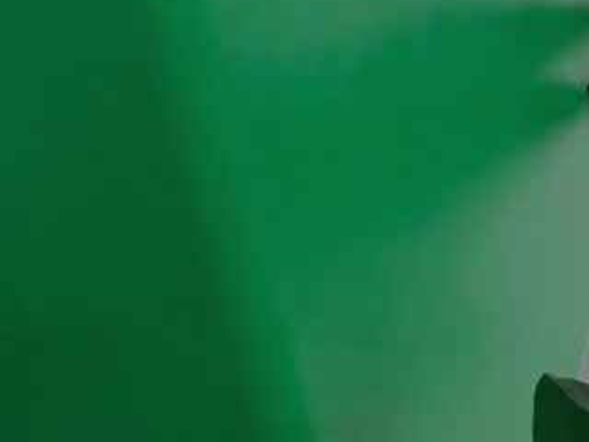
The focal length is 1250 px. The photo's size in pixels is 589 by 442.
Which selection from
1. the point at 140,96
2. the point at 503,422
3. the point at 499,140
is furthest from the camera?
the point at 499,140

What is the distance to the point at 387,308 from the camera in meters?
0.216

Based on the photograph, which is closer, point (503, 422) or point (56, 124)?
point (56, 124)

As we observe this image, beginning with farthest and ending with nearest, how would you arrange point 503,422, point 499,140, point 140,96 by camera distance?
point 499,140 → point 503,422 → point 140,96

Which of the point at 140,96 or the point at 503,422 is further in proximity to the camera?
the point at 503,422

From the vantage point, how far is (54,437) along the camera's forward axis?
0.186 meters

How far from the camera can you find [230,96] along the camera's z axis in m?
0.166

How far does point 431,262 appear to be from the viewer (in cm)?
24.3

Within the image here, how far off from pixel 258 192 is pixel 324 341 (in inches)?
1.15

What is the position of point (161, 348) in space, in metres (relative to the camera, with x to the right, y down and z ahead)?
(-0.019, 0.018, 0.175)

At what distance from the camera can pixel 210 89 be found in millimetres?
161

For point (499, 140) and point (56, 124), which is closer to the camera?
point (56, 124)

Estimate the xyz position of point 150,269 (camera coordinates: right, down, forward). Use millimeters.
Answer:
(-20, 7, 170)

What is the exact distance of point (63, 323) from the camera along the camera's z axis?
177 mm

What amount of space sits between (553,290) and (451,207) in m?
0.094

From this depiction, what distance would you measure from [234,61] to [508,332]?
14.6cm

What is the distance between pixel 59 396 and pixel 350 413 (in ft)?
0.147

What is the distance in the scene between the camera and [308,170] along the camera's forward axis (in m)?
0.189

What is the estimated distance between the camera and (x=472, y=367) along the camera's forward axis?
0.262m

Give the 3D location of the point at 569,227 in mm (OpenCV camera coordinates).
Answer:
(81, 2, 375)

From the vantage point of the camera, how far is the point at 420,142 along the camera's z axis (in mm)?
244

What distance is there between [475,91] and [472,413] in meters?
0.075
